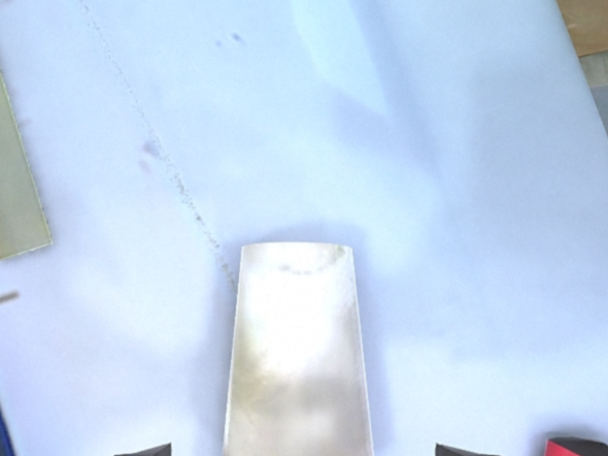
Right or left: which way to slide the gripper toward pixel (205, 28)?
left
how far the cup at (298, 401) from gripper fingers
1.7 centimeters
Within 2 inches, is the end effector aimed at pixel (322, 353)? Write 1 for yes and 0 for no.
1
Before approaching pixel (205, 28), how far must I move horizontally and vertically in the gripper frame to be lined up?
left by 5.1 centimeters, then up by 20.7 centimeters
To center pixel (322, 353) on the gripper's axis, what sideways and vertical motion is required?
right by 1.0 centimeters, then up by 3.2 centimeters
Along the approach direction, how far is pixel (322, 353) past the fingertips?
1.8 centimeters
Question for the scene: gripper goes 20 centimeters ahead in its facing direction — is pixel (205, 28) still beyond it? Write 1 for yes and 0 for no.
0
